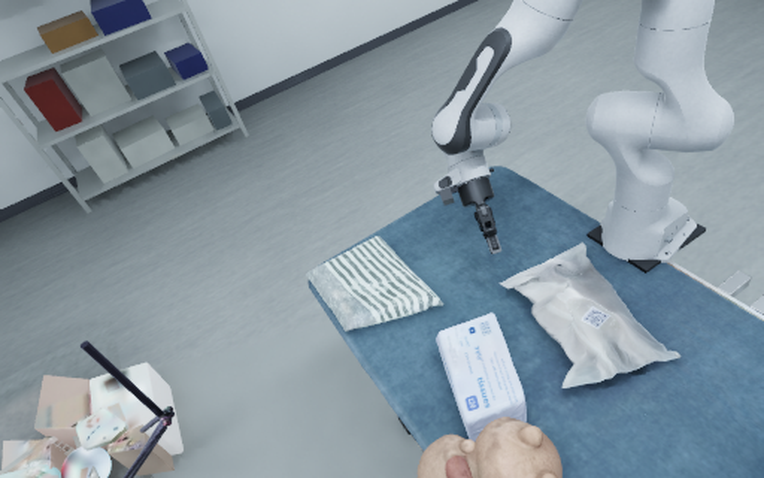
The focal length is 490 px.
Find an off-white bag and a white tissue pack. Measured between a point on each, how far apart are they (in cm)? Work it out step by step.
Off-white bag: pixel (573, 287), depth ≈ 106.3 cm
White tissue pack: pixel (473, 341), depth ≈ 98.7 cm
Offset in the image plane ≈ 25.3 cm
Depth offset = 106.3 − 98.7 = 7.6 cm
Total distance = √(offset in the image plane² + depth offset²) = √(25.3² + 7.6²) = 26.4 cm
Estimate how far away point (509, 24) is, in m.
0.872
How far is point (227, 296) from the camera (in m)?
2.458
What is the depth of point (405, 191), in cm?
276.6
